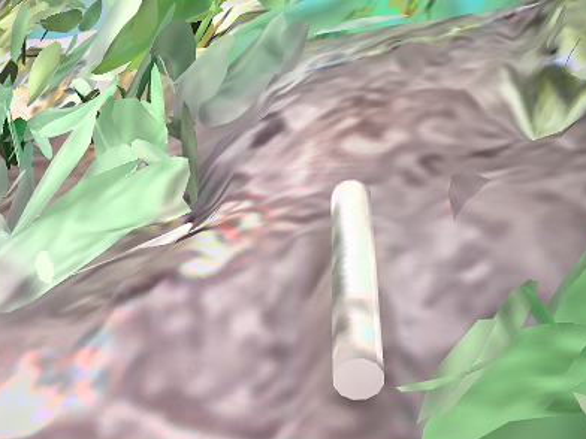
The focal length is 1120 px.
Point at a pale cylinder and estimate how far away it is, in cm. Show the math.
Position in the image: (349, 294)
Endpoints: (332, 290), (377, 288)
Span in the image = sqrt((377 - 332)^2 + (290 - 288)^2) = 45 px
Physical span: about 1.3 cm
Distance = focal length * physical span / span in the image = 1120 * 1.3 / 45 = 32.4 cm
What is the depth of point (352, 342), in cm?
29.0
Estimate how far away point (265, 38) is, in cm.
50.5
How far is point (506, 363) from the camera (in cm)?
29.1
